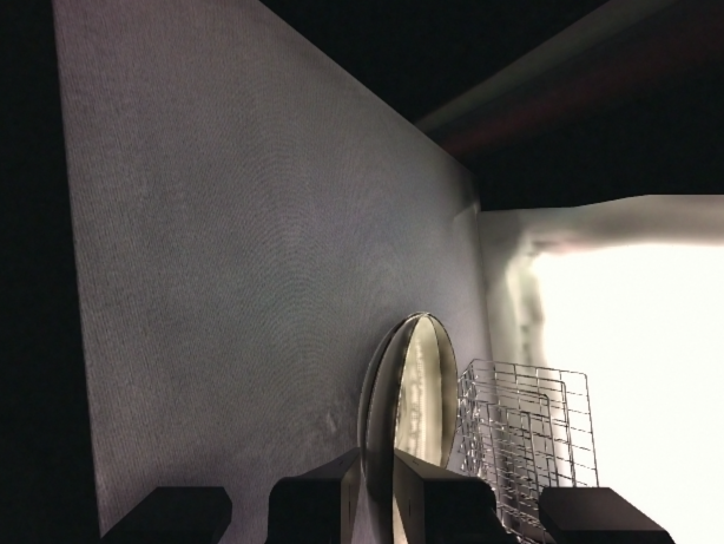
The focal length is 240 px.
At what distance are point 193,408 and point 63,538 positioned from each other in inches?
26.53

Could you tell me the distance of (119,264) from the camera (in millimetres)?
109

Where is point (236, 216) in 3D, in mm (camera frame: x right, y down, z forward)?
(-76, -34, 149)

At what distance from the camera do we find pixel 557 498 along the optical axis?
0.289ft

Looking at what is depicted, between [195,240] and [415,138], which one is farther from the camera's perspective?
[415,138]

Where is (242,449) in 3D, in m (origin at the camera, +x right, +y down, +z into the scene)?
(-0.068, 0.102, 0.140)

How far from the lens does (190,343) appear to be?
0.414 ft

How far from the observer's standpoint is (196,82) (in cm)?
13.8

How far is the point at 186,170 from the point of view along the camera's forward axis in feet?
0.43

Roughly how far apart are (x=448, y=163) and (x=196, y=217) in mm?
417

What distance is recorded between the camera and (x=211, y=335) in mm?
134

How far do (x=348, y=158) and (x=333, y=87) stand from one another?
6.3cm

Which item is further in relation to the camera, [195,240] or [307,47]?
[307,47]

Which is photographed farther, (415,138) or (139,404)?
(415,138)

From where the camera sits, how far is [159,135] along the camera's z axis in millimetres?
124

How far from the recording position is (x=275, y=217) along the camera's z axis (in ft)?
0.55

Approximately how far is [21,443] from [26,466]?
0.04 m
